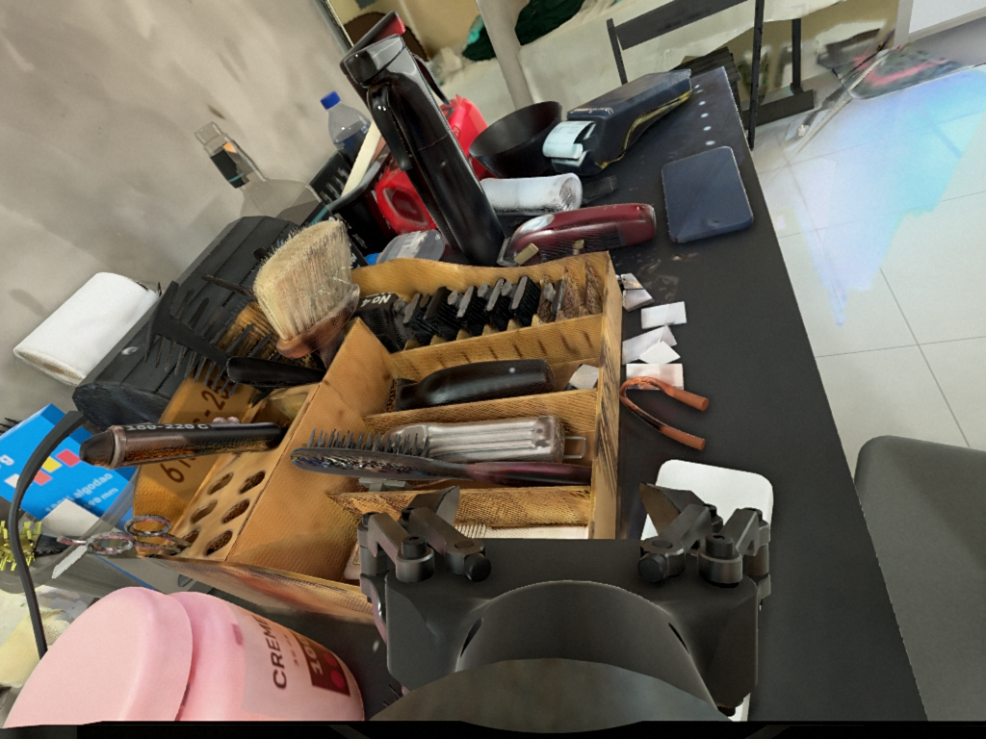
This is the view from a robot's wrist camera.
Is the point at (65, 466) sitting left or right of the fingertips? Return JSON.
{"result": "left"}
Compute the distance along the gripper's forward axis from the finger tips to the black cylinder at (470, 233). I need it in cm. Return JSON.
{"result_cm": 33.6}
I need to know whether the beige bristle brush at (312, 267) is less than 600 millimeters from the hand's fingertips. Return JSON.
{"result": true}
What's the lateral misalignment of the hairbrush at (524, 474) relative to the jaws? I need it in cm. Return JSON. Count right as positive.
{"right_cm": -1.3}
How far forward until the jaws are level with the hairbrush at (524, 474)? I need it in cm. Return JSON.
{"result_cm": 9.9}
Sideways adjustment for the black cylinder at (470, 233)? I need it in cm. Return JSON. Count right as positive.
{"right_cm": -8.1}
